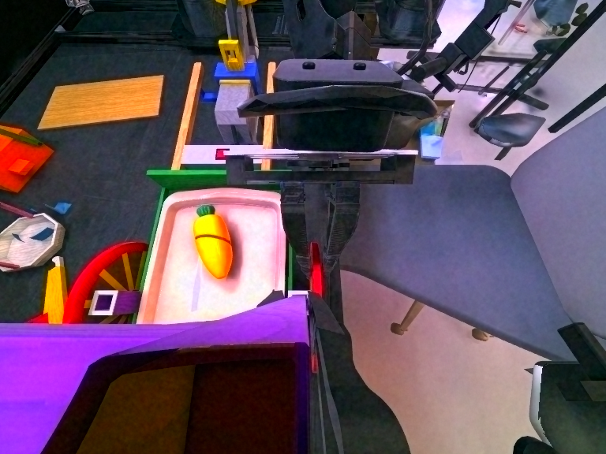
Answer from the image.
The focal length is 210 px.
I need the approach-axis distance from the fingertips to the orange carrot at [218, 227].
10.2 cm
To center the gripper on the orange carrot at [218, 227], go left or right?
left
